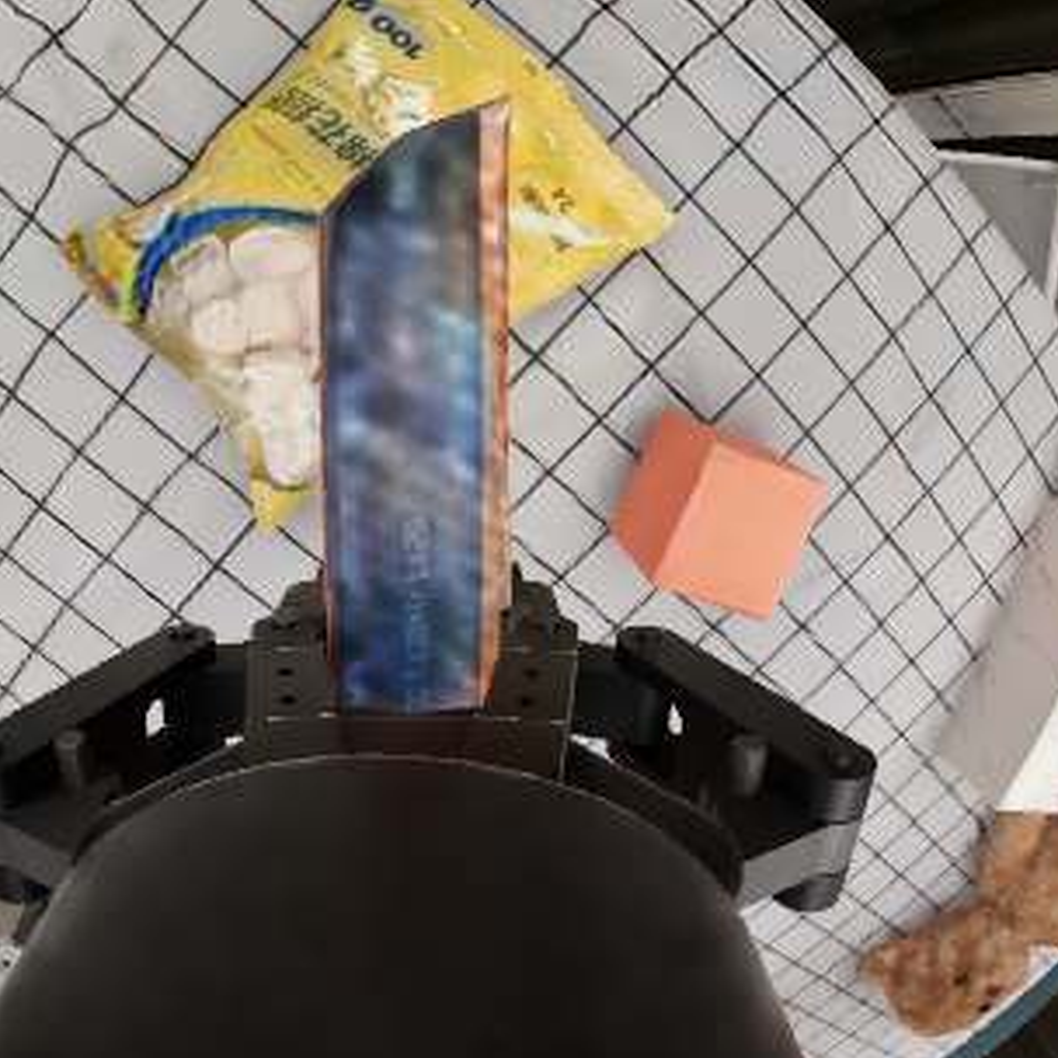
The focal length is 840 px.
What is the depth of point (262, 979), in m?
0.040
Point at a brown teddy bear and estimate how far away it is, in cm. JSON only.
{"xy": [972, 951], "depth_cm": 51.3}
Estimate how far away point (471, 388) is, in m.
0.151
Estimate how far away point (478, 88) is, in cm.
33.1
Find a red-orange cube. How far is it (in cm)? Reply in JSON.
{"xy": [739, 516], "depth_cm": 36.5}
